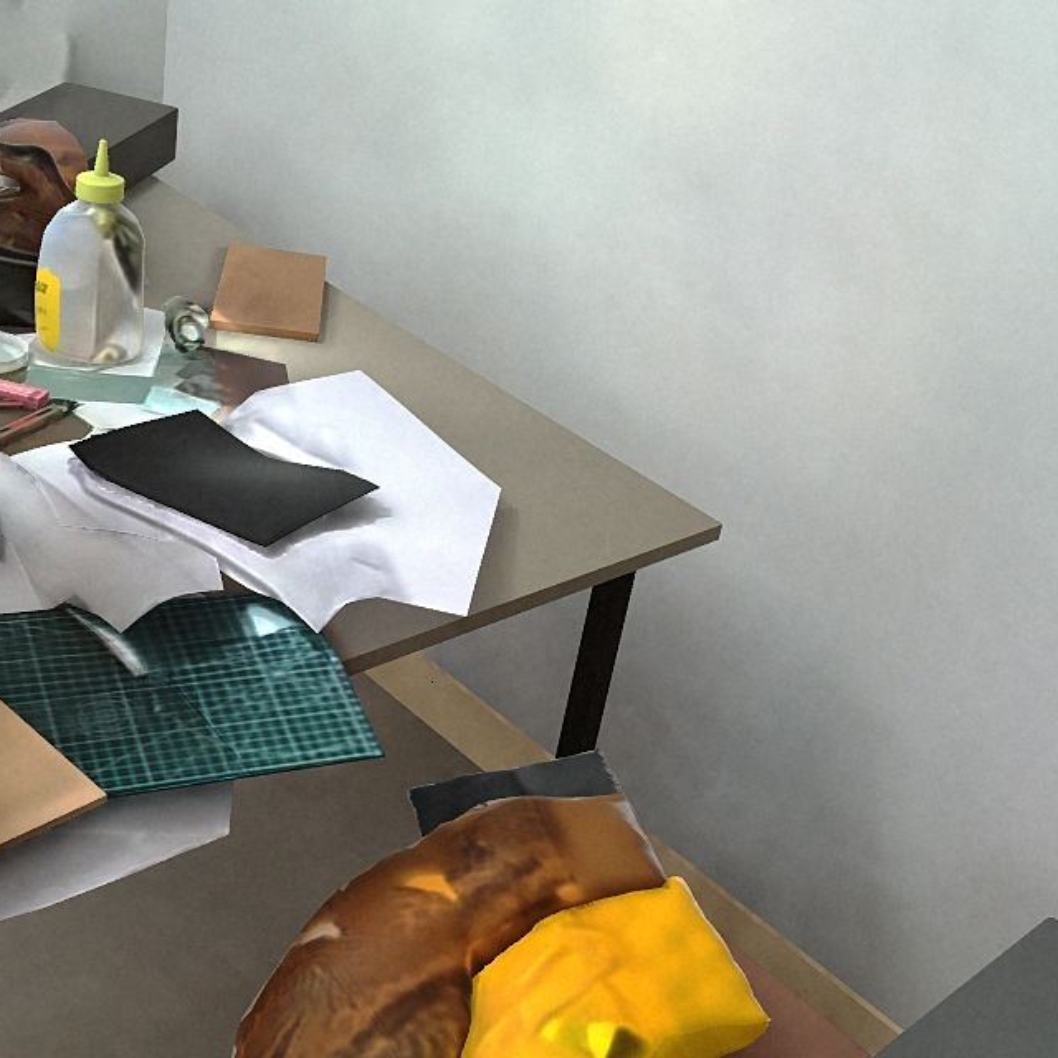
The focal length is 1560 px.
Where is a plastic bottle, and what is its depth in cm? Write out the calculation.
Pixel: (76, 270)
Edges: (88, 363), (91, 203)
Size in pixels = sqrt((91 - 88)**2 + (363 - 203)**2) = 160 px
Actual size ~ 15.5 cm
Depth = focal length * actual size / size in pixels = 1560 * 15.5 / 160 = 151.1 cm
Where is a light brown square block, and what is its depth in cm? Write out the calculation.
Pixel: (290, 300)
Edges: (218, 285), (322, 299)
Size in pixels = sqrt((322 - 218)**2 + (299 - 285)**2) = 105 px
Actual size ~ 11.5 cm
Depth = focal length * actual size / size in pixels = 1560 * 11.5 / 105 = 170.9 cm
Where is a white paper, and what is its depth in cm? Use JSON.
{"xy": [63, 564], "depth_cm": 120.6}
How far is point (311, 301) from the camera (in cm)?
175.6
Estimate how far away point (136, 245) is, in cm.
151.2
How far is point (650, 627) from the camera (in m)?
1.966
